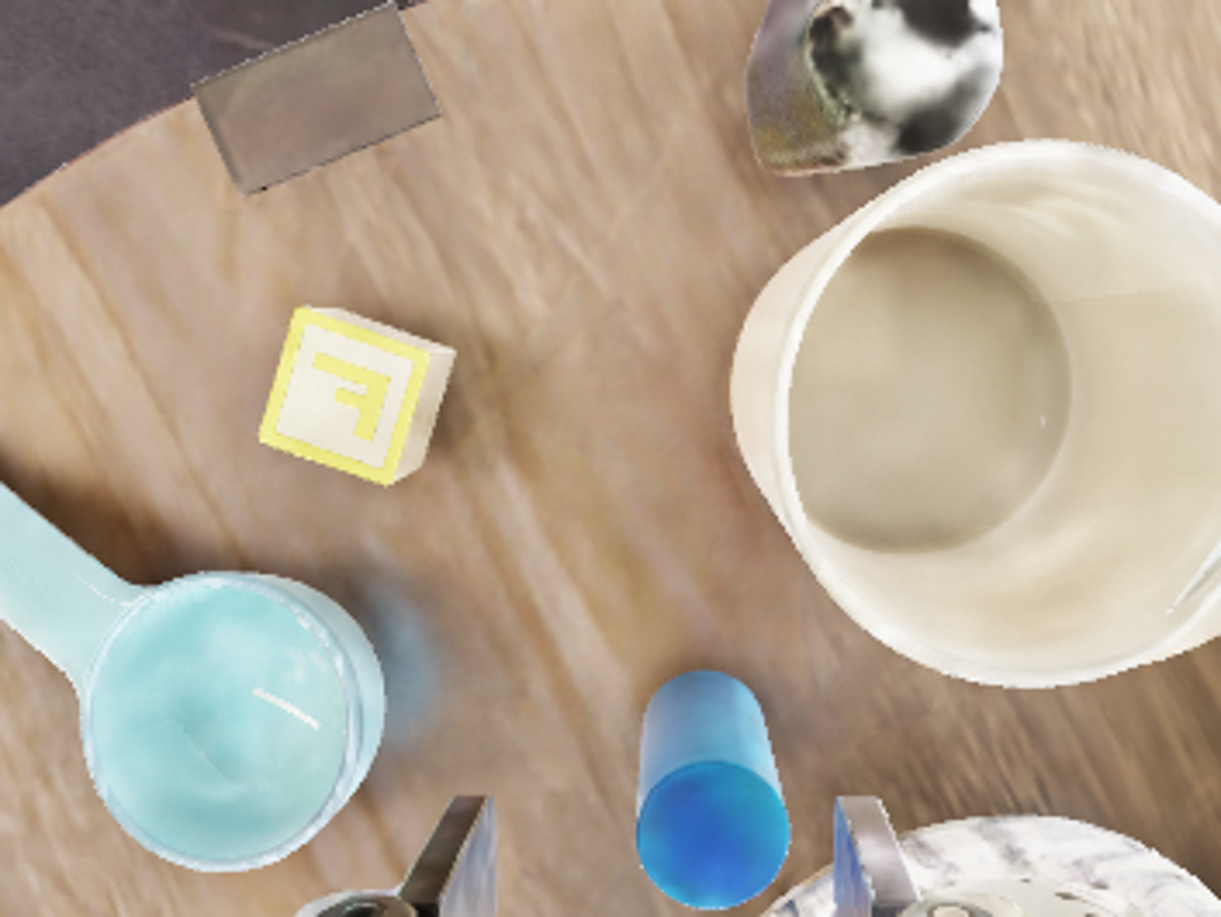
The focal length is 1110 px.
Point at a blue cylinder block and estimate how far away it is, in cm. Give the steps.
Position in the image: (724, 794)
Edges: (639, 790), (781, 790)
Size in pixels = 781 - 639 = 142 px
Actual size: about 2.7 cm
Depth = focal length * actual size / size in pixels = 1110 * 2.7 / 142 = 21.1 cm
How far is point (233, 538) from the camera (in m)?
0.261
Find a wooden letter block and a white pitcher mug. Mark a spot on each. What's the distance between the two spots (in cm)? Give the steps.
Wooden letter block: at (368, 378), depth: about 22.7 cm
White pitcher mug: at (990, 327), depth: about 25.3 cm
Difference in the image plane: about 13.5 cm
Depth difference = 25.3 - 22.7 = 2.6 cm
Total distance = sqrt(difference in the image plane^2 + depth difference^2) = sqrt(13.5^2 + 2.6^2) = 13.7 cm
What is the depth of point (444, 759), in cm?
26.8
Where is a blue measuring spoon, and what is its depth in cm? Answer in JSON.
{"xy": [226, 769], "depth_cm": 25.7}
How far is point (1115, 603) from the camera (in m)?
0.181
